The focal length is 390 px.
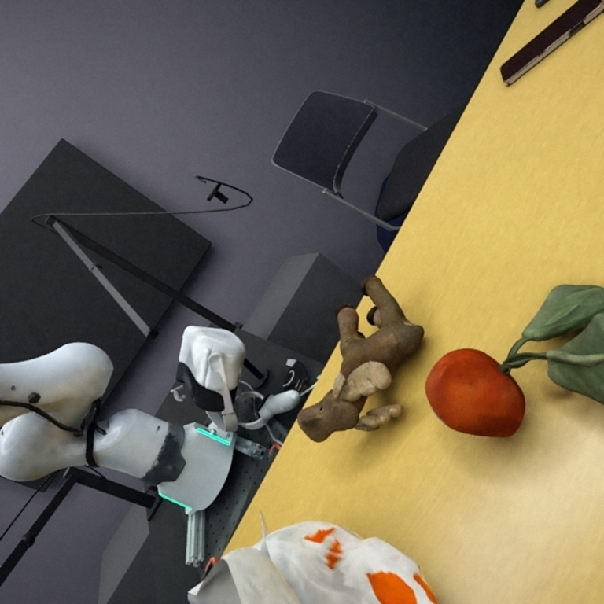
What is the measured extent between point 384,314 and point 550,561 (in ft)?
0.970

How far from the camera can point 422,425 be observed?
0.431m

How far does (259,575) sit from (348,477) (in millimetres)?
218

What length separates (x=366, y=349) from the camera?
47.8 cm

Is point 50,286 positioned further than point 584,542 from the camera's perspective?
Yes

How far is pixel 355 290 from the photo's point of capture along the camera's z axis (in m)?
1.989

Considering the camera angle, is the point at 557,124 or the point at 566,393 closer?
the point at 566,393

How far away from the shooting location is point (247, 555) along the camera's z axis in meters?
0.287

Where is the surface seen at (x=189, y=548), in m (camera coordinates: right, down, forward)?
(-0.216, 0.475, 0.754)

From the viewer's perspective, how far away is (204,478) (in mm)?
763

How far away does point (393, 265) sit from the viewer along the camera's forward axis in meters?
0.660

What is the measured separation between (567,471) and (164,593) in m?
0.855

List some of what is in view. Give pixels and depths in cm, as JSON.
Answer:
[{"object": "red plush vegetable", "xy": [479, 410], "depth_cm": 31.1}, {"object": "controller", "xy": [271, 403], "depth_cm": 78.3}, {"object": "headset", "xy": [220, 356], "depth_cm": 72.3}, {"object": "chair", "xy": [322, 125], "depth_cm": 157.6}]

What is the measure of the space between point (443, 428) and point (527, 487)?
0.100 meters

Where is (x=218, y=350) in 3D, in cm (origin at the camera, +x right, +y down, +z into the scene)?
(-15.6, 9.0, 72.8)

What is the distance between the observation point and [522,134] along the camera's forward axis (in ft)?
1.881

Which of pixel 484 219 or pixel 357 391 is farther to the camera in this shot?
pixel 484 219

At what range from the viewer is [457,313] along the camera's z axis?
1.578ft
